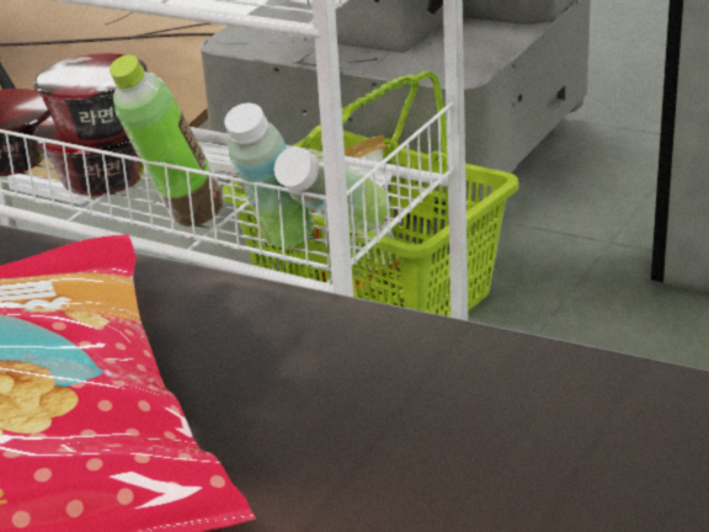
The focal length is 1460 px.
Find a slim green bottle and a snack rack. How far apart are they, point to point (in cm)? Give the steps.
Slim green bottle: pixel (164, 120), depth ≈ 143.8 cm
Snack rack: pixel (332, 182), depth ≈ 134.5 cm
Gap in the image plane ≈ 17.3 cm
Depth gap = 143.8 - 134.5 = 9.3 cm
Straight-line distance = √(gap in the image plane² + depth gap²) = √(17.3² + 9.3²) = 19.6 cm
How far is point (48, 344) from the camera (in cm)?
62.2
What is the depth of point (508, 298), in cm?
208.5
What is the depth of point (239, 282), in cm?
73.6
